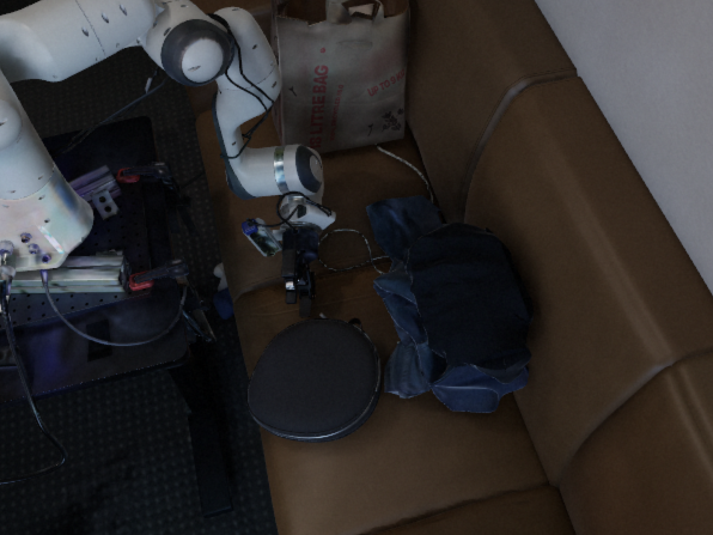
**distance from camera to the black zippered case at pixel x=341, y=391? Give it in feet. Just the number.**
4.8

**Is the distance from the camera to the spot at pixel x=550, y=517 smaller than the distance from the camera to the spot at pixel x=396, y=7?**
yes

**Tell me how far into the scene the paper shopping bag at pixel x=334, y=116 sits, measured from the camera. Give it in feet. Just the number.**
6.0

**How far away from the viewer does the dark navy clothing at pixel x=449, y=297 sit? Give it in feet. Just the number.**
4.5

